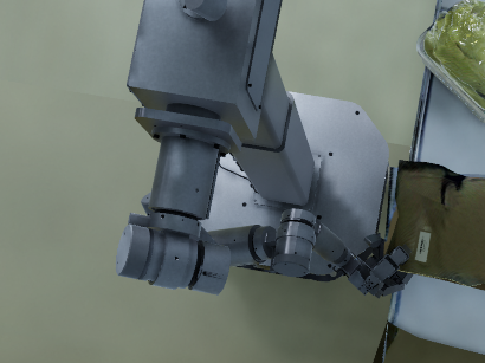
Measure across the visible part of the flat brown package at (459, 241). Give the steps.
Real span ≈ 21.0 cm
Endpoints: (452, 280), (472, 177)
Span in the image = √((472 - 452)² + (280 - 177)²) = 105 px
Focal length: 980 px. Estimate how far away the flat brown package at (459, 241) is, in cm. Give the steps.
Distance = focal length × real span / span in the image = 980 × 21.0 / 105 = 196.0 cm
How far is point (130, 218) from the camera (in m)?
1.557
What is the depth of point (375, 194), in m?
2.817
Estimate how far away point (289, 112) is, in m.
2.199
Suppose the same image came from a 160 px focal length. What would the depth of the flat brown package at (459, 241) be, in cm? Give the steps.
Distance = focal length × real span / span in the image = 160 × 21.0 / 105 = 32.0 cm
